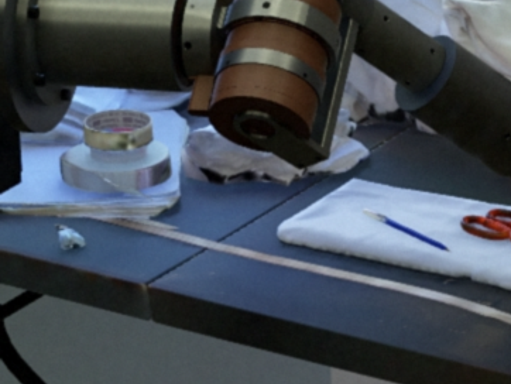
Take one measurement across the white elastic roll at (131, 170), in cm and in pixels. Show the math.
Physical span: about 12.8 cm
Opposite edges: (61, 173), (172, 169)
Span in the image = sqrt((172 - 61)^2 + (173 - 169)^2) = 111 px
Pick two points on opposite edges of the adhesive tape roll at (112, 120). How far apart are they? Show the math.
Physical span: about 7.8 cm
Opposite edges: (83, 129), (152, 129)
Span in the image = 152 - 83 = 69 px
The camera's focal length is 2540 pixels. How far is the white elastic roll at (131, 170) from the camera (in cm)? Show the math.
Depth = focal length * physical span / span in the image = 2540 * 12.8 / 111 = 292.9 cm
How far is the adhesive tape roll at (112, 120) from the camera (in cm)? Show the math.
Depth = focal length * physical span / span in the image = 2540 * 7.8 / 69 = 287.1 cm
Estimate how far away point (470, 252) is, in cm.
273.5
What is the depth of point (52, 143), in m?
3.05
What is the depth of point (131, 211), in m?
2.88
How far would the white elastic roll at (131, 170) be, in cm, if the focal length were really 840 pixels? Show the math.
Depth = focal length * physical span / span in the image = 840 * 12.8 / 111 = 96.9 cm
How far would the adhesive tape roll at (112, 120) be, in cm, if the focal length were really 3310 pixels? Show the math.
Depth = focal length * physical span / span in the image = 3310 * 7.8 / 69 = 374.2 cm
